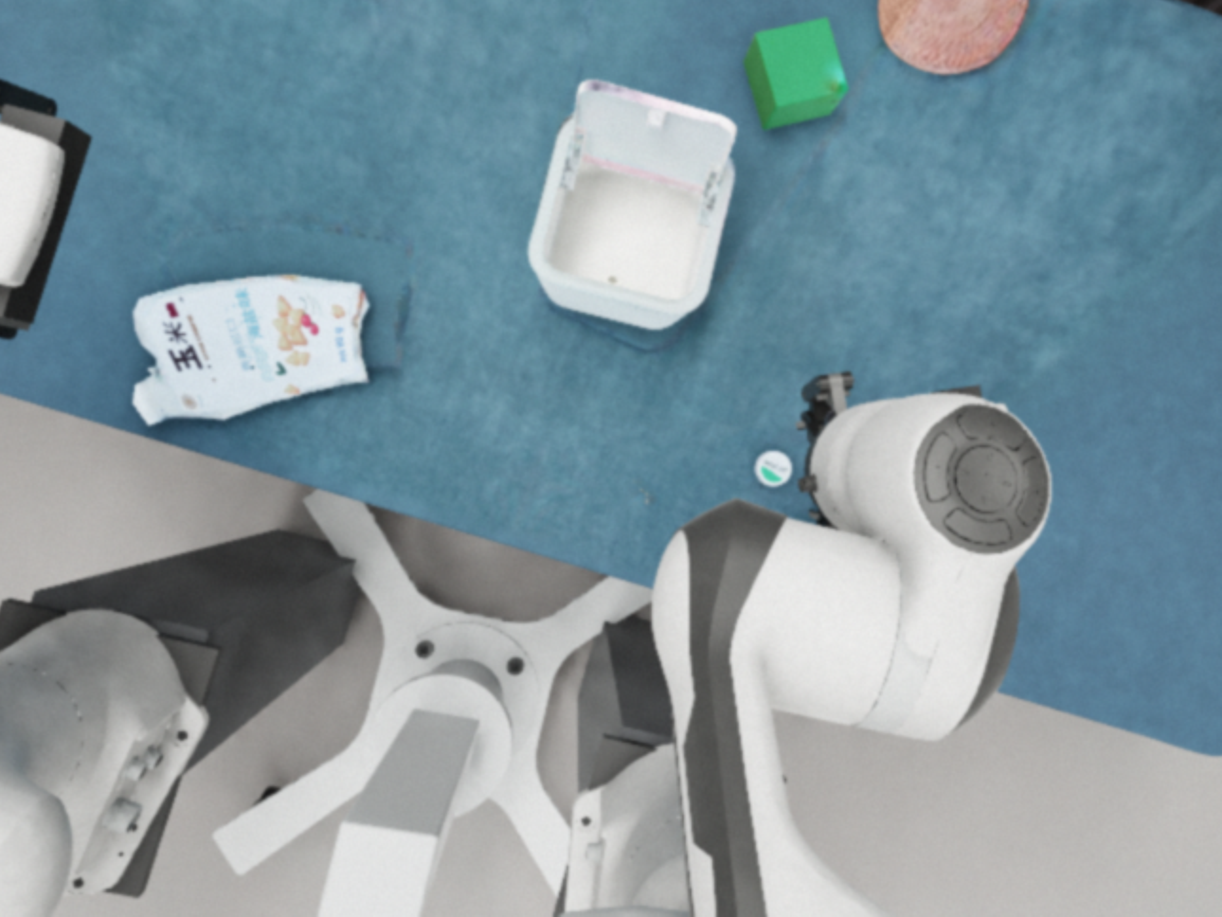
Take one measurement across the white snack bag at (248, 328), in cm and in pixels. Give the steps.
Real size ≈ 11.0 cm
Edges: (244, 278), (256, 407)
Size in pixels = √((256 − 244)² + (407 − 278)²) = 130 px
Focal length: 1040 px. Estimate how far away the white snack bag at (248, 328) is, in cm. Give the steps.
Distance = focal length × real size / size in pixels = 1040 × 11.0 / 130 = 88.0 cm
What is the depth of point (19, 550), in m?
1.494
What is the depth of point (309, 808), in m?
1.427
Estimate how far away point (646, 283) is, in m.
0.961
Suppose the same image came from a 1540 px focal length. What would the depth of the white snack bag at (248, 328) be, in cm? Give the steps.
Distance = focal length × real size / size in pixels = 1540 × 11.0 / 130 = 130.3 cm
